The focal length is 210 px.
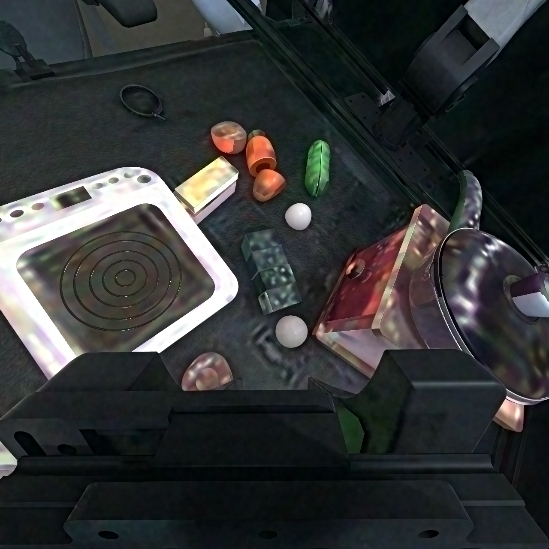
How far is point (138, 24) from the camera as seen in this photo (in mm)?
394

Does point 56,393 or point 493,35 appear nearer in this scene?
point 56,393

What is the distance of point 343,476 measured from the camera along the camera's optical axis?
32 mm

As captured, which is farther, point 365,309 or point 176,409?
point 365,309

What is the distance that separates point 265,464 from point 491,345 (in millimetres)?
148

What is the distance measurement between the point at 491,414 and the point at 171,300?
7.87 inches

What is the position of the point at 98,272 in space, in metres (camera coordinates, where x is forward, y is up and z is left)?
(0.179, 0.001, 0.148)

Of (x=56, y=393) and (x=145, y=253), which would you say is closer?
(x=56, y=393)

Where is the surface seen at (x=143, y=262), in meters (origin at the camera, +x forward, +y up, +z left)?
(0.191, 0.011, 0.118)

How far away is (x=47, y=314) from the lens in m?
0.161

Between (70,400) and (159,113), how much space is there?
353 mm

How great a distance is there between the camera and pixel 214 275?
0.208 metres

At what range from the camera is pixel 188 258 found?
20.5 cm

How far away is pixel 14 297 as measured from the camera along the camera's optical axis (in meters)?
0.159

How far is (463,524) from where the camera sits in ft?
0.083

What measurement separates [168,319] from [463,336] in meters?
0.208

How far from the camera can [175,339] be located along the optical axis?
18.2cm
